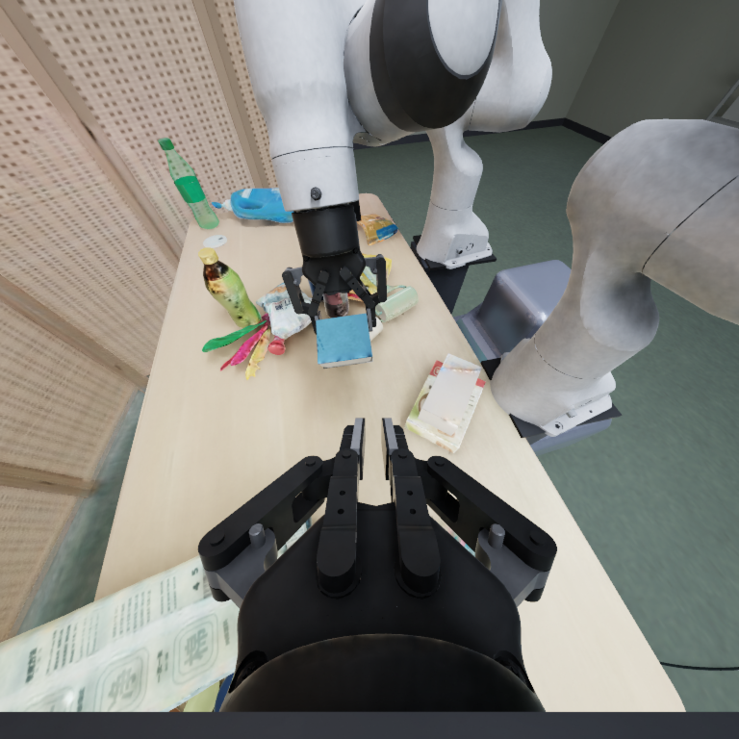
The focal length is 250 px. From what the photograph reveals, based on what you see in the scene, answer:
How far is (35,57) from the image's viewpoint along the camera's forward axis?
62.1 cm

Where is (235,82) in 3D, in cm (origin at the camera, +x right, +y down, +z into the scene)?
(-47.6, -101.8, 90.2)

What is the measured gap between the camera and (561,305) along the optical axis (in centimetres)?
34.5

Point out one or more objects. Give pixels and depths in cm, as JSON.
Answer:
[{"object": "green soda bottle", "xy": [191, 191], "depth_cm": 76.5}, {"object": "colourful feather shuttlecock", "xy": [265, 342], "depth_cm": 58.6}, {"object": "blue box", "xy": [334, 341], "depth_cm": 32.6}, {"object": "green lint roller", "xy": [394, 307], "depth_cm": 59.0}, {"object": "white box", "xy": [452, 387], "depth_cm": 43.1}, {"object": "orange snack bag", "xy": [382, 228], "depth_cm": 80.7}]

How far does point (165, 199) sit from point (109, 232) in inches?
8.82

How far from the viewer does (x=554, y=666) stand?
310 mm

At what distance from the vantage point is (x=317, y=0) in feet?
0.649

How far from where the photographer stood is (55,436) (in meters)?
0.988

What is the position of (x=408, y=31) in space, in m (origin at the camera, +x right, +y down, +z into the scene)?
(0.026, -0.230, 0.173)

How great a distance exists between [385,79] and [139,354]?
1540mm

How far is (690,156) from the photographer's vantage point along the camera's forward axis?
210 millimetres

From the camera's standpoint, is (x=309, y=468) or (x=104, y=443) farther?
(x=104, y=443)

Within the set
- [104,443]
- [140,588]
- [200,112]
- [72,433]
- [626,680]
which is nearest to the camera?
[140,588]

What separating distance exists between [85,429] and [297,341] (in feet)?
3.944

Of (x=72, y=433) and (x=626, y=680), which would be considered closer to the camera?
(x=626, y=680)

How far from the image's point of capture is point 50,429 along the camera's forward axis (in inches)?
38.27

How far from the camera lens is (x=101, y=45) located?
0.677 m

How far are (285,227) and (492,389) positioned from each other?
2.707ft
